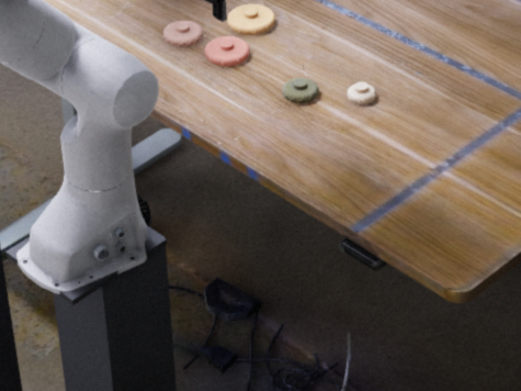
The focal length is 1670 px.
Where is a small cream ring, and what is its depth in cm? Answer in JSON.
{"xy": [361, 89], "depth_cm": 301.0}
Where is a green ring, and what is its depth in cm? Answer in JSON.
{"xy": [306, 87], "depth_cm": 303.5}
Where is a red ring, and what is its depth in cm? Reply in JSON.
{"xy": [216, 55], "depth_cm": 313.9}
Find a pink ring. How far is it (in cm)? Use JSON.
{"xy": [177, 32], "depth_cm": 320.9}
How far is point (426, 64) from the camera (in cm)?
310.8
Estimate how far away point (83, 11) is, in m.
3.319
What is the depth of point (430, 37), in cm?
317.7
